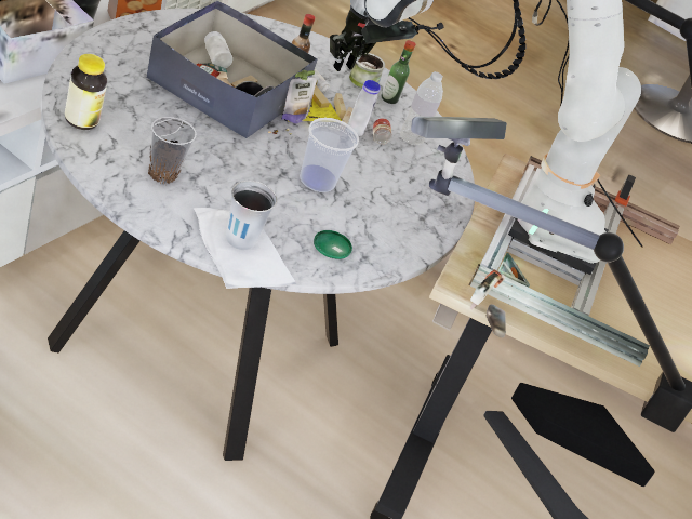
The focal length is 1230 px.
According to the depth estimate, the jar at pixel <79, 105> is 2.69 meters from the camera.
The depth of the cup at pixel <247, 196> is 2.59 meters.
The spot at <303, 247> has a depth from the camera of 2.66 meters.
